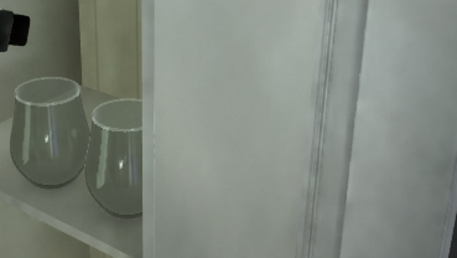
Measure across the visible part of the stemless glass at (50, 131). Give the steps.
Actual span ≈ 12.2 cm
Edge pixels: (50, 76), (50, 189)
Span in the image = 189 - 76 = 113 px
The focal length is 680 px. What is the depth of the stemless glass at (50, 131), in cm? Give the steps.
Distance from the camera = focal length × actual span / span in the image = 680 × 12.2 / 113 = 73.4 cm
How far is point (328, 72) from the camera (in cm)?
78.4
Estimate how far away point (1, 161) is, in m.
0.789
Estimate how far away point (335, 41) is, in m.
0.766
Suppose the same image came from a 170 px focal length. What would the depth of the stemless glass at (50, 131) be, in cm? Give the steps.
Distance from the camera = focal length × actual span / span in the image = 170 × 12.2 / 113 = 18.4 cm
